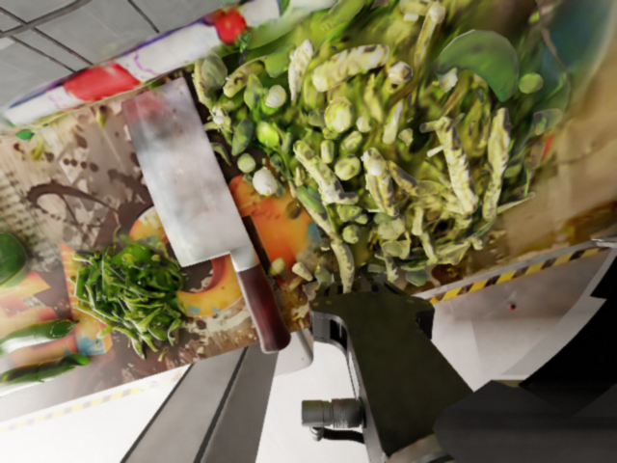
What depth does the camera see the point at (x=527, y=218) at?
Somewhere near 199 millimeters.
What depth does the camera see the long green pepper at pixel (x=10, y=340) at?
Somewhere near 212 millimeters.
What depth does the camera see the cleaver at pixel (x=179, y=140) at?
Somewhere near 184 millimeters.
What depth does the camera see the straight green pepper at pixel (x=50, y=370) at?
Somewhere near 221 millimeters.
